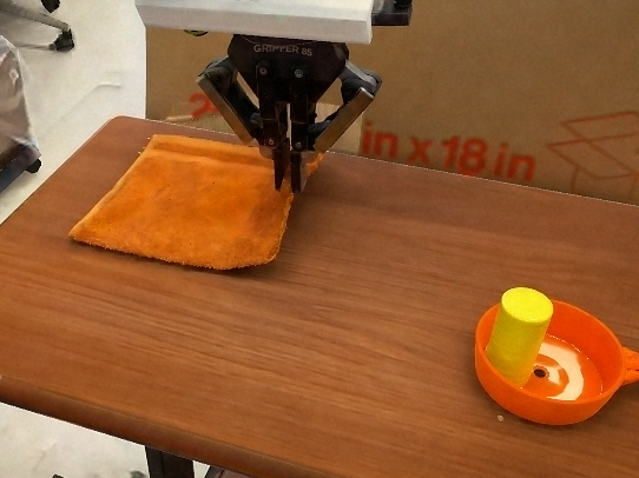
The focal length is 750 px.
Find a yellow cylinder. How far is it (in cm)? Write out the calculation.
Location: (514, 330)
Endpoints: (492, 326), (541, 343)
Size in pixels = sqrt((541 - 492)^2 + (343 - 326)^2) = 52 px
Physical size: about 2.9 cm
Depth = focal length * physical size / size in pixels = 750 * 2.9 / 52 = 41.8 cm
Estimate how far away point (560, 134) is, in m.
0.65
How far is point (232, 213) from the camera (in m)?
0.61
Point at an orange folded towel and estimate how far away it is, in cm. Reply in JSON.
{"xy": [236, 211], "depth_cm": 61.0}
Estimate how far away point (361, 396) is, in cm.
47.2
